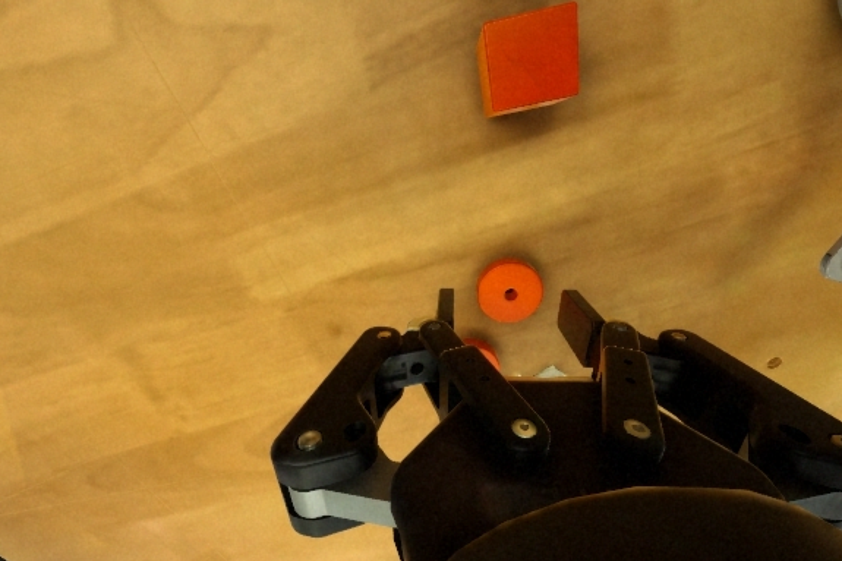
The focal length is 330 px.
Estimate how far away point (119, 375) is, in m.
0.220
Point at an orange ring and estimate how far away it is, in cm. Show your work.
Pixel: (532, 298)
Opposite edges: (476, 290), (543, 290)
Span in pixels = 543 − 476 = 67 px
Physical span ≈ 3.7 cm
Depth = focal length × physical span / span in pixels = 330 × 3.7 / 67 = 18.2 cm
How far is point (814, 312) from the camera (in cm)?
19.8
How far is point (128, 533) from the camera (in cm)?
29.4
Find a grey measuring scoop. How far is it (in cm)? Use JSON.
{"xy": [841, 265], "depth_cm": 12.7}
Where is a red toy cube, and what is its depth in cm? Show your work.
Pixel: (527, 62)
Opposite edges: (479, 69), (578, 49)
Span in pixels = √((578 − 479)² + (69 − 49)²) = 101 px
Physical span ≈ 3.8 cm
Depth = focal length × physical span / span in pixels = 330 × 3.8 / 101 = 12.4 cm
